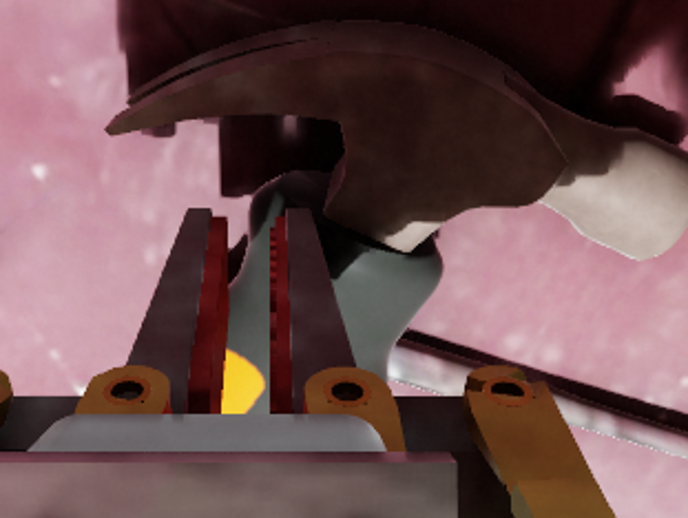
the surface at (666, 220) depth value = 7.0 in
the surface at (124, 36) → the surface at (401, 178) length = 2.7 in
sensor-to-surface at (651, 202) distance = 6.9 in
